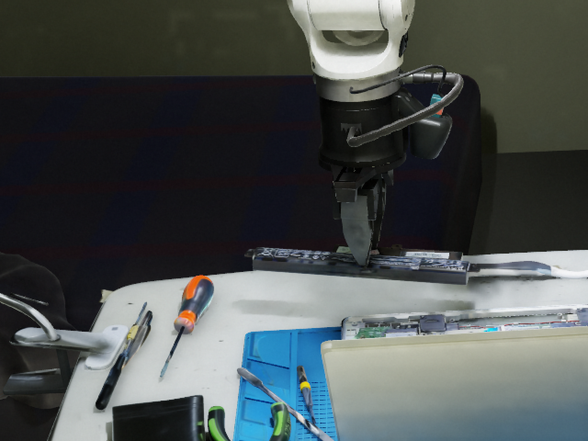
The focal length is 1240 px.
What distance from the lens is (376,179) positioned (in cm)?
111.2

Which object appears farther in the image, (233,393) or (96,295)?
(96,295)

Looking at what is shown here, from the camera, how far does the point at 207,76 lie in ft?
8.305

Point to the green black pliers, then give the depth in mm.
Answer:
(277, 435), 1014 mm

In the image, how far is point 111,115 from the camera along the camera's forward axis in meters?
2.382

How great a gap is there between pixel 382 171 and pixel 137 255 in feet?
2.693

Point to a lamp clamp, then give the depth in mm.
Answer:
[100, 356], 1170 mm

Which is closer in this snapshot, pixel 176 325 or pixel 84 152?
pixel 176 325

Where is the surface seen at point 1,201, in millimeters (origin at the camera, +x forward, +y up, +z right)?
(2067, 31, -488)

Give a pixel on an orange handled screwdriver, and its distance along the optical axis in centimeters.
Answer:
(193, 305), 121.1 centimeters

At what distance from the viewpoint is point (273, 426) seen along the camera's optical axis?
1.050 meters

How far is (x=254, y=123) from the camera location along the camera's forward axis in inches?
89.78

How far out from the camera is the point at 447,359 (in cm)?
84.4

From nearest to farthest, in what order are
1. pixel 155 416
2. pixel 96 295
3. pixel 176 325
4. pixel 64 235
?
pixel 155 416 < pixel 176 325 < pixel 96 295 < pixel 64 235

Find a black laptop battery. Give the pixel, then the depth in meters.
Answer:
(273,258), 1.178 meters

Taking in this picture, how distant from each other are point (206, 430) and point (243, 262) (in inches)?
29.69

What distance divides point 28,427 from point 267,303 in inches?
21.59

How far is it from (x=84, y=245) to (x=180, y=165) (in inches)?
11.90

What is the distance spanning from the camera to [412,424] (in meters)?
0.942

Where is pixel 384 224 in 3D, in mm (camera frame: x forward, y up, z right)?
(1871, -6, 137)

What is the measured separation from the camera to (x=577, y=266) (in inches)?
49.31
